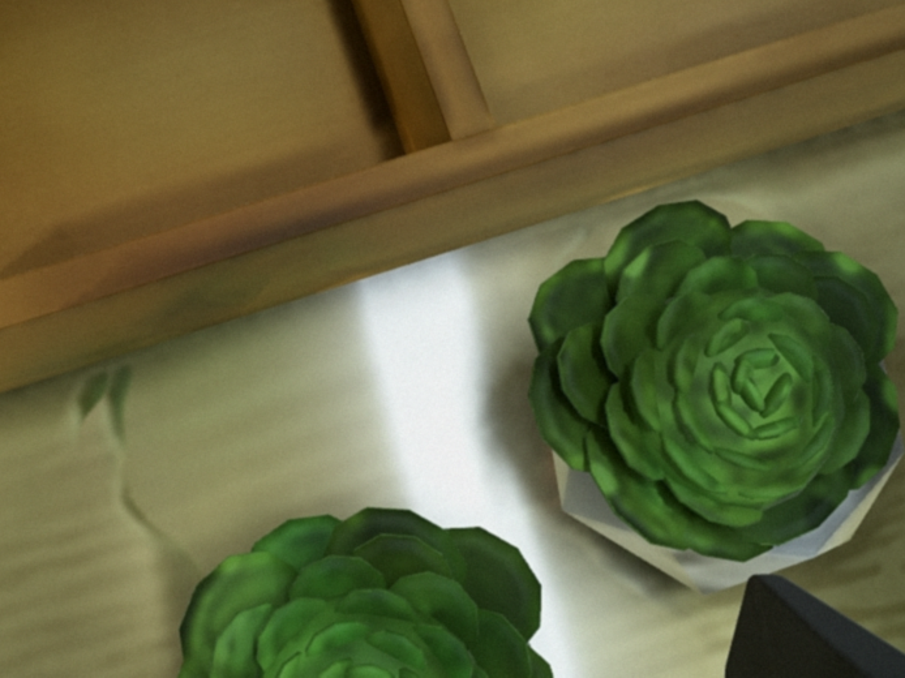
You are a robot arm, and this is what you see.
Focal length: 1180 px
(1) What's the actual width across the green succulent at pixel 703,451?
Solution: 69 mm
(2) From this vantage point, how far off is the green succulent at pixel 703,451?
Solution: 192 mm
